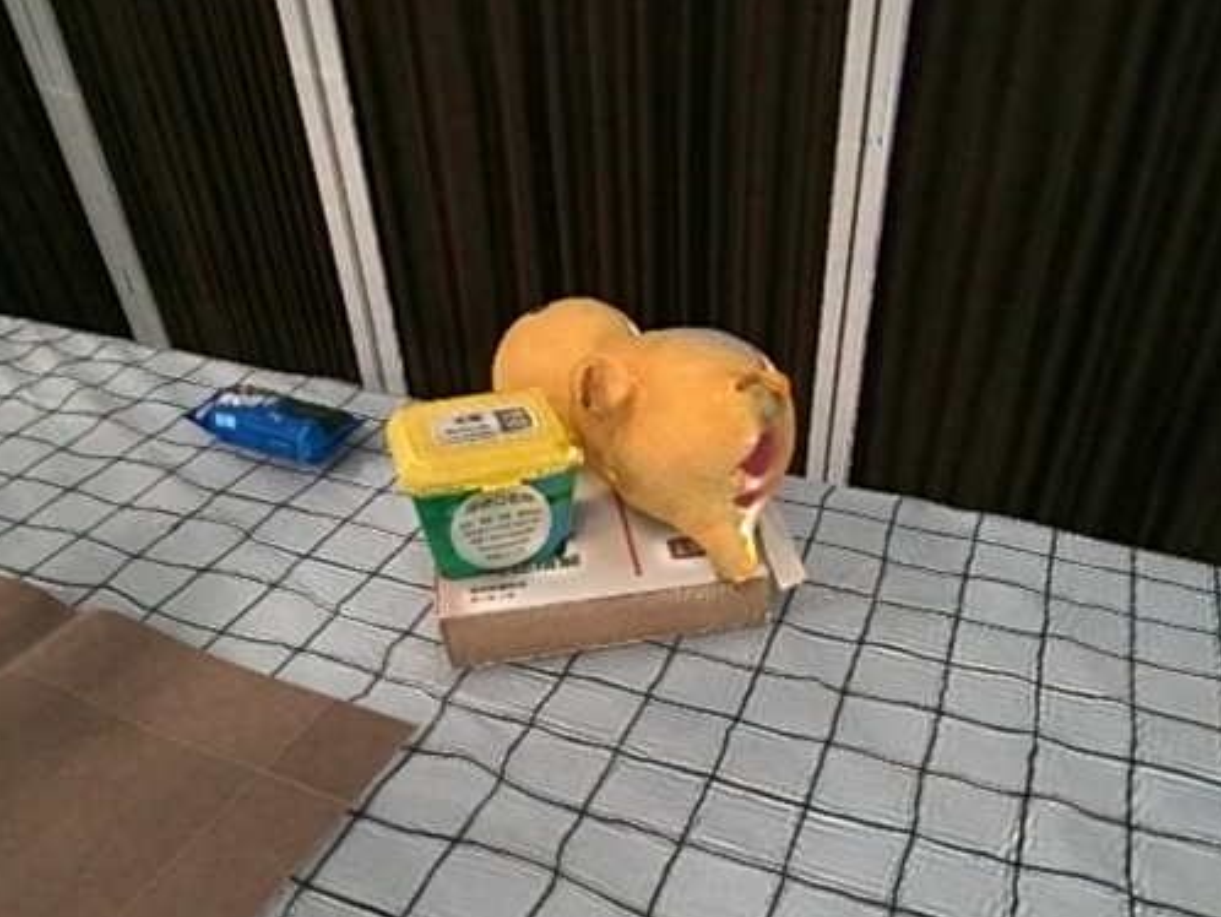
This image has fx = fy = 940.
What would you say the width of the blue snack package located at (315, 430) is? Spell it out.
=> two inches
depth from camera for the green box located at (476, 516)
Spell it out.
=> eighteen inches
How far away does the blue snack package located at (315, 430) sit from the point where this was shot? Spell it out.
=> twenty-five inches
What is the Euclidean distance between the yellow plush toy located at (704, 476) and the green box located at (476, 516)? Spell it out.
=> five inches
